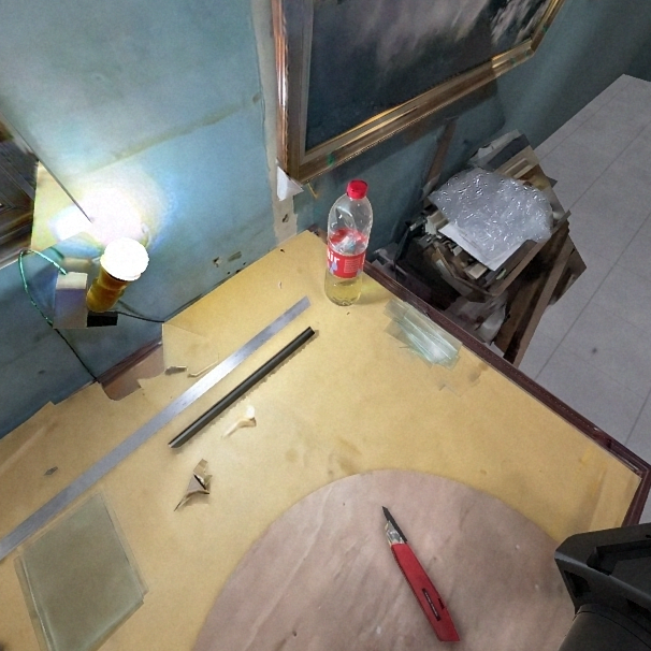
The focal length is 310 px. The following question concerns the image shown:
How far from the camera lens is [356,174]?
0.89 meters

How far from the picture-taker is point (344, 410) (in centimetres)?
62.5

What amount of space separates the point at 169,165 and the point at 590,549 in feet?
2.40

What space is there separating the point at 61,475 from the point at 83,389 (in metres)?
0.16

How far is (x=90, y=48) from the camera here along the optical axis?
13.04 inches

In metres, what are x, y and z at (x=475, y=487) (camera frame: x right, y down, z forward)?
(0.263, 0.284, 0.574)

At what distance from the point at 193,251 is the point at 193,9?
0.38 m

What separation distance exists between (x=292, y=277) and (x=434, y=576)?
63.4cm

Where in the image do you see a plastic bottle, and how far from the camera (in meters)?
(338, 279), 0.663 meters

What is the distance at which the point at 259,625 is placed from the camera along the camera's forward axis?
1.507ft

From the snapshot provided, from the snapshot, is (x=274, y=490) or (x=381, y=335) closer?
(x=274, y=490)

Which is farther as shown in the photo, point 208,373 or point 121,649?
point 208,373

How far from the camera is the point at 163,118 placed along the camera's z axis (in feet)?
1.42

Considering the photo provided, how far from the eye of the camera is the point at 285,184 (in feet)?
2.01

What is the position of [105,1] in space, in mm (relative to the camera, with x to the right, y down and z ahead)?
(-242, -357, 316)

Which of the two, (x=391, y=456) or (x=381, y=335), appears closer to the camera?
(x=391, y=456)

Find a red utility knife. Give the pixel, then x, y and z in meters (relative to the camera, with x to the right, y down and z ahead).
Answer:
(398,544), at (0.113, 0.343, 0.510)

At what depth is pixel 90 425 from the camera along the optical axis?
57.8 cm

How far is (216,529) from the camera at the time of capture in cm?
51.5
